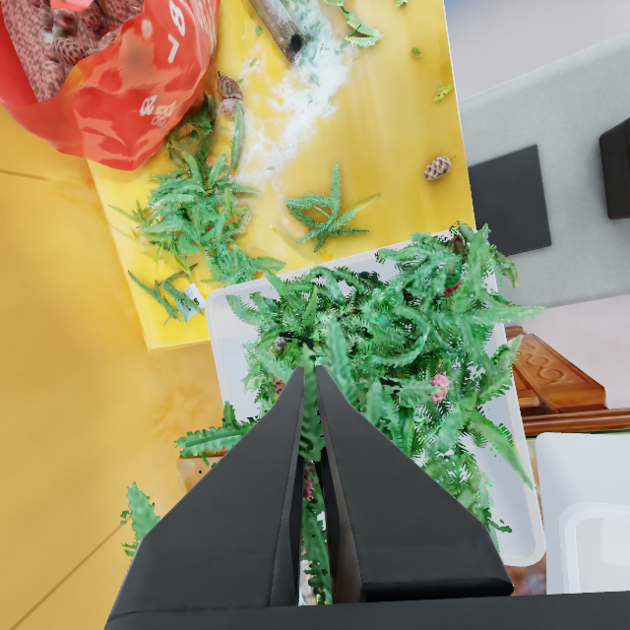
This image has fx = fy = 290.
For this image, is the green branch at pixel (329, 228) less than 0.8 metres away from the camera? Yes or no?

Yes

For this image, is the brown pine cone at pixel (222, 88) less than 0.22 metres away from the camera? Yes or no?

No

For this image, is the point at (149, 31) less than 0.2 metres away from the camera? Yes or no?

No

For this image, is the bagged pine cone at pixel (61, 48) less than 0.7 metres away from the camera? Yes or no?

Yes

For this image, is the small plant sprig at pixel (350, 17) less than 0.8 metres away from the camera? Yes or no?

Yes

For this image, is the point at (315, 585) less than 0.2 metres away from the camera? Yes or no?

Yes

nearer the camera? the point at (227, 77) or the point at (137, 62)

point at (137, 62)

